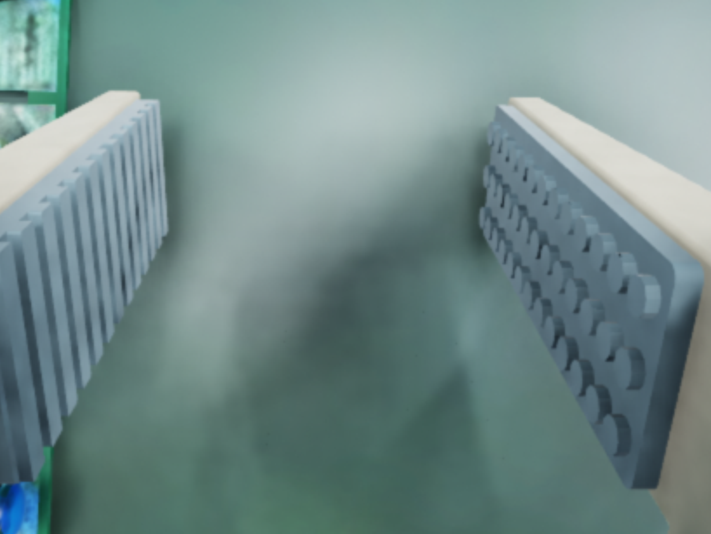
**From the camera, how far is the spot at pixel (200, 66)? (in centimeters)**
10.8 centimeters

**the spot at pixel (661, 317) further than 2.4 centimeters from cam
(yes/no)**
yes

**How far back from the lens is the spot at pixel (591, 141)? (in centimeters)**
7.7 centimeters

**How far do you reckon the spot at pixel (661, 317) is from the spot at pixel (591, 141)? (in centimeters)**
3.1 centimeters

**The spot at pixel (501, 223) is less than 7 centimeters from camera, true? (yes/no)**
no

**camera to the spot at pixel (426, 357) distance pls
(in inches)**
4.3 inches

